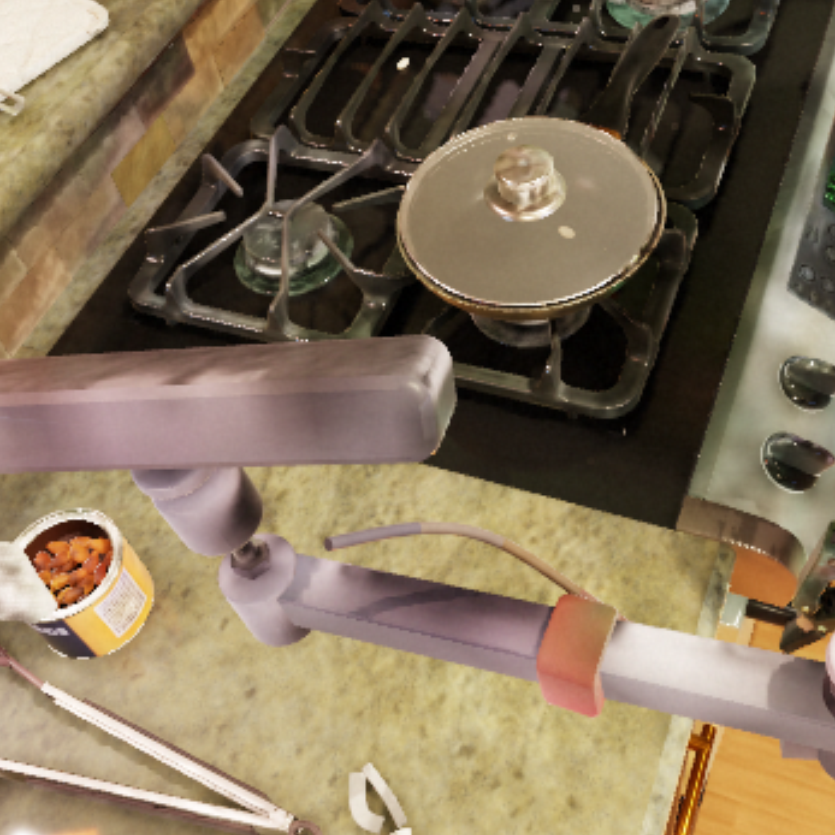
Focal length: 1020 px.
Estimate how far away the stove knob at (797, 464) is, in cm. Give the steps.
True span ≈ 4.6 cm
Edge pixels: (762, 447), (820, 476)
Apparent span = √((820 − 762)² + (476 − 447)²) = 65 px
Depth = focal length × true span ÷ apparent span = 1020 × 4.6 ÷ 65 = 72.2 cm
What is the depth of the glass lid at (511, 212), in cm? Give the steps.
True span ≈ 19.0 cm
Edge pixels: (400, 212), (656, 212)
Apparent span = 656 − 400 = 256 px
Depth = focal length × true span ÷ apparent span = 1020 × 19.0 ÷ 256 = 75.7 cm
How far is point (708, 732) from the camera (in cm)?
73.8
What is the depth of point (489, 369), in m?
0.808
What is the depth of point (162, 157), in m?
1.039
